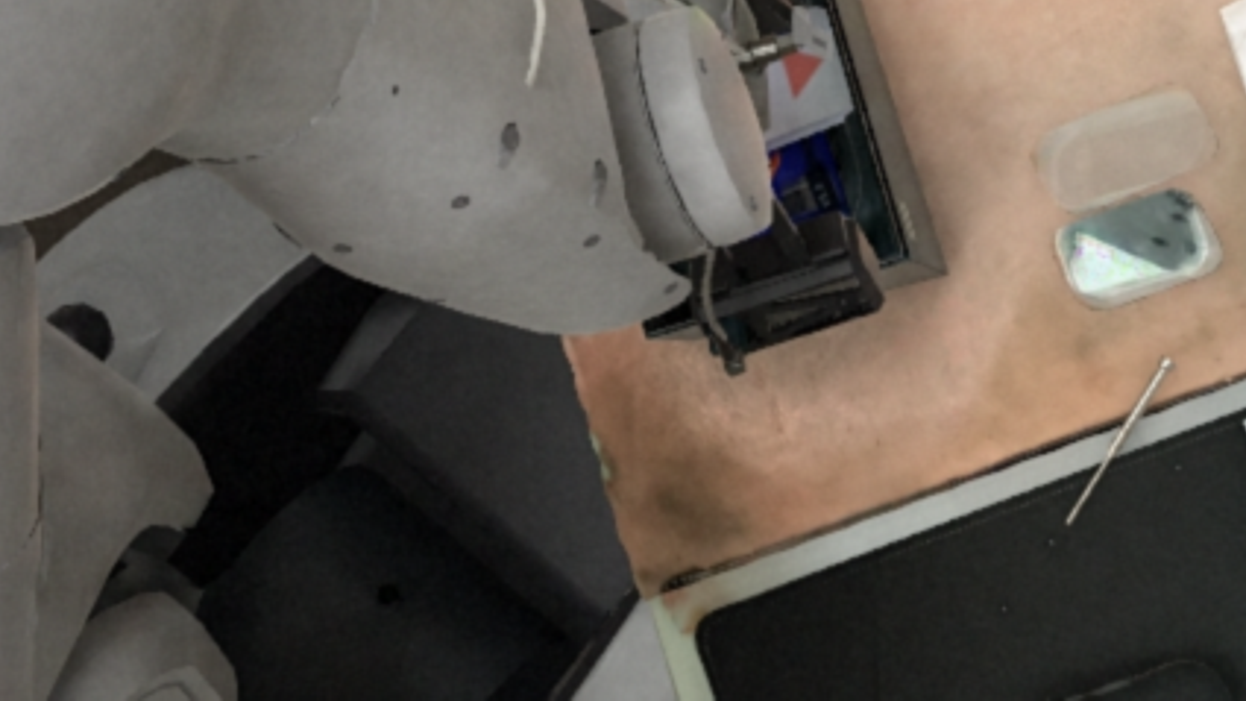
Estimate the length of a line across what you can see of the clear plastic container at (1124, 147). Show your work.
Physical size ≈ 7.3 cm
Endpoints: (1042, 181), (1204, 115)
Apparent size = √((1204 - 1042)² + (181 - 115)²) = 175 px
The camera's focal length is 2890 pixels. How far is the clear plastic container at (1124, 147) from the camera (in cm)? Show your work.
Depth = focal length × physical size / apparent size = 2890 × 7.3 / 175 = 120.6 cm
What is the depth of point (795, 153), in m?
1.20
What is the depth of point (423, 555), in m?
1.78
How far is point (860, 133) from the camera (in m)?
1.18
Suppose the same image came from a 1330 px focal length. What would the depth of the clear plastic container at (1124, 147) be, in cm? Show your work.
Depth = focal length × physical size / apparent size = 1330 × 7.3 / 175 = 55.5 cm
